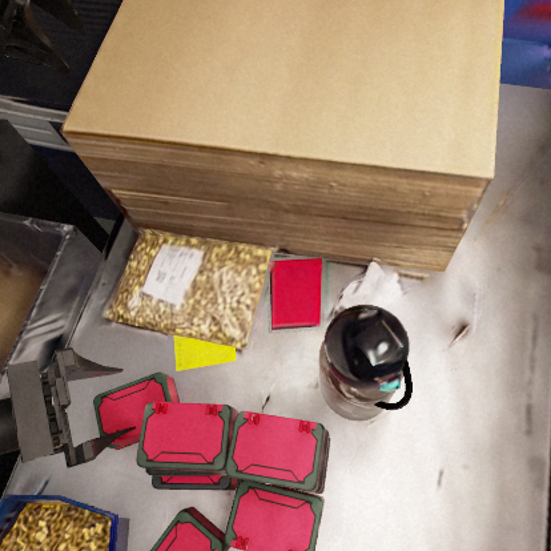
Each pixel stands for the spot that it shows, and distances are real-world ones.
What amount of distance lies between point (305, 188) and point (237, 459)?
327 mm

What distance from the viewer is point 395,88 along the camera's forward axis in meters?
0.558

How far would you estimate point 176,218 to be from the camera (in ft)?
2.338

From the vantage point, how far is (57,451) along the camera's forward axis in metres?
0.556

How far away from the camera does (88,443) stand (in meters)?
0.500

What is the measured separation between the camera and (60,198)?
1115 mm

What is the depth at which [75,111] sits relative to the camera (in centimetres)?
59.6

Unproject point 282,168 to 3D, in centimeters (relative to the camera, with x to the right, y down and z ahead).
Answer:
(1.0, -12.5, 55.6)

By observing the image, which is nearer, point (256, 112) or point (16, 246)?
point (256, 112)

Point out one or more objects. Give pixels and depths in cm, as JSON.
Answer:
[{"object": "red case", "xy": [189, 534], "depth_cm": 55.8}]

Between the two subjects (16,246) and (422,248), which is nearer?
(422,248)

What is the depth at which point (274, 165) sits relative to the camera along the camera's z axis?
554 mm

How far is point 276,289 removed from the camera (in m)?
0.720

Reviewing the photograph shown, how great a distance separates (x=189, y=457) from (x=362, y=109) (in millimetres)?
441

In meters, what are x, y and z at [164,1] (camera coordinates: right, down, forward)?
(-0.149, -0.369, 0.662)

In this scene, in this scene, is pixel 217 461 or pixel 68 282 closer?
pixel 217 461

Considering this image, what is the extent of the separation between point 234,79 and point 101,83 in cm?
16.8

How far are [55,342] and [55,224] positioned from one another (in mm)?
173
